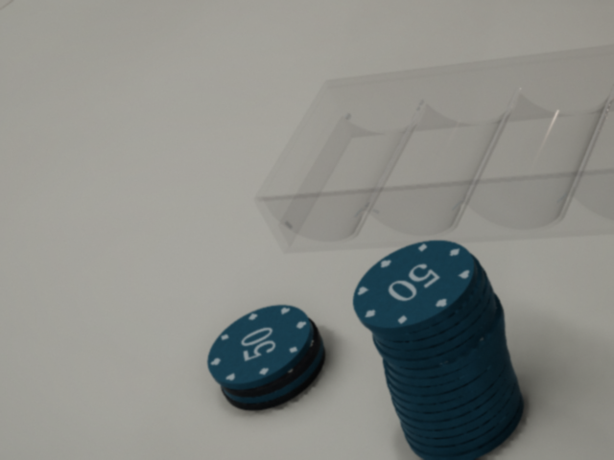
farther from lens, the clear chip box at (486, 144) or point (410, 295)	The clear chip box at (486, 144)
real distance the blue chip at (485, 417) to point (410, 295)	1.7 in
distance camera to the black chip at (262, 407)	21.5 in
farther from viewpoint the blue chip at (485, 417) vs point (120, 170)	Point (120, 170)
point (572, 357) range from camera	19.9 in
